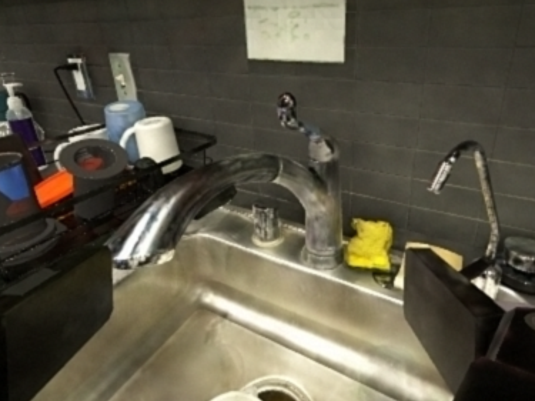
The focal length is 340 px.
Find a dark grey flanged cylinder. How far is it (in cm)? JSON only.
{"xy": [92, 161], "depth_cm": 49.6}
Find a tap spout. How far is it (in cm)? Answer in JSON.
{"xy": [314, 189], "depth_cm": 42.2}
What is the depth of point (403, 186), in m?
0.534
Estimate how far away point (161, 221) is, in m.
0.261
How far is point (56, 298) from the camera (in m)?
0.075
